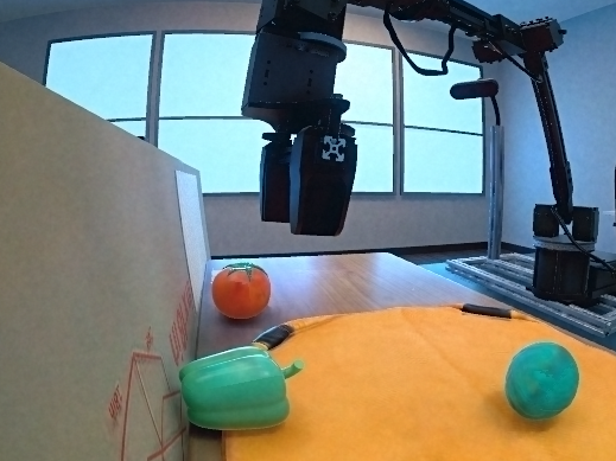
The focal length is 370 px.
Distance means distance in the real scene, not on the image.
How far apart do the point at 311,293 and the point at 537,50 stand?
382 mm

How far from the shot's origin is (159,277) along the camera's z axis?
0.208 meters

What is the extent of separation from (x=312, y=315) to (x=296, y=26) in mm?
274

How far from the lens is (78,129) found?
9.7 cm

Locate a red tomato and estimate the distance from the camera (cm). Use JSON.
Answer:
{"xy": [242, 289], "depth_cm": 33.4}

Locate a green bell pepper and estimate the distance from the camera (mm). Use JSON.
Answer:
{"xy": [249, 396], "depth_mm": 168}

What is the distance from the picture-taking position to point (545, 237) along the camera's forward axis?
1.457ft

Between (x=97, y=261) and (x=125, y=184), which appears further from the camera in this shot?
(x=125, y=184)

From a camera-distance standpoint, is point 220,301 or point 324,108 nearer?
point 324,108

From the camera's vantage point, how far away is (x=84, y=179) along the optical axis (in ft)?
0.334

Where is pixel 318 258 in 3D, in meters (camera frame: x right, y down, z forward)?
(0.019, 0.050, 0.642)

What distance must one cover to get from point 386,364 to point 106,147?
23.0cm

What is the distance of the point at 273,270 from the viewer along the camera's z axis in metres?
0.556

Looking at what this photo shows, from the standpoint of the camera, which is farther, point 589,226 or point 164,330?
point 589,226

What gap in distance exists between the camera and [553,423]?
0.517ft

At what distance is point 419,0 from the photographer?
0.212m

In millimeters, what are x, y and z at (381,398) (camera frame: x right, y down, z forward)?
(45, 106, 210)

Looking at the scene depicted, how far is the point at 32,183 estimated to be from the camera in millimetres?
67

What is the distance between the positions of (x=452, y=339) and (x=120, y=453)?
275mm
